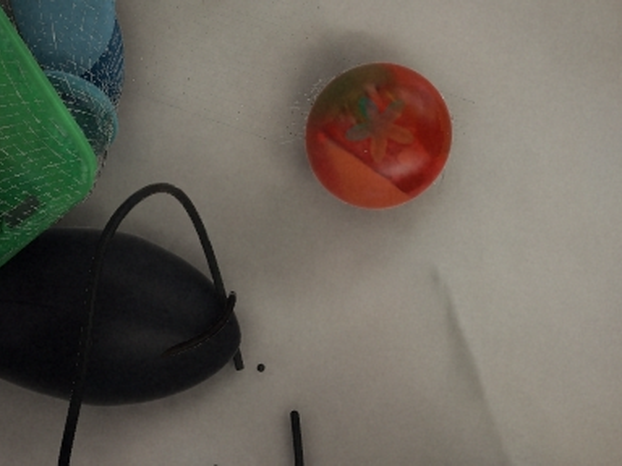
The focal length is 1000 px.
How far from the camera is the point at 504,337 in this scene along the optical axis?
1.428 ft

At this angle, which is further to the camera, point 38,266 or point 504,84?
point 504,84

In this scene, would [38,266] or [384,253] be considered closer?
[38,266]

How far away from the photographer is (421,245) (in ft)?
1.451

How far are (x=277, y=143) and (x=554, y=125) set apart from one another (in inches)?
4.90

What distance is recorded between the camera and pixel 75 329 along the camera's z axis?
1.319ft

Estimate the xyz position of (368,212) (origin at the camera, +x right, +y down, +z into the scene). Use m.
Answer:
(0.026, -0.009, 0.445)

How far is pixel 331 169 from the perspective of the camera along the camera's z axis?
0.405 metres

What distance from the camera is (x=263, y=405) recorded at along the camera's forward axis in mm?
438

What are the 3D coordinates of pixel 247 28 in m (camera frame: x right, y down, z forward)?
(-0.029, -0.094, 0.458)

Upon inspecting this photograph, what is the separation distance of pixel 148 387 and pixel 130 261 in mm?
53

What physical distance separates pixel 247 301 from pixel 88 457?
0.317 feet

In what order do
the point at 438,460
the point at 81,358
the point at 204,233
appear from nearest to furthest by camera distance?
the point at 81,358, the point at 204,233, the point at 438,460

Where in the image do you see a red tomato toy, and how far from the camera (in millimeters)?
(400, 154), 397 millimeters

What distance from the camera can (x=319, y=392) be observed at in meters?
0.437

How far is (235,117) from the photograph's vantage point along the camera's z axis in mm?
454

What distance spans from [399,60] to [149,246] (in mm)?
140

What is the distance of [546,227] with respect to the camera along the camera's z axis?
44.0cm
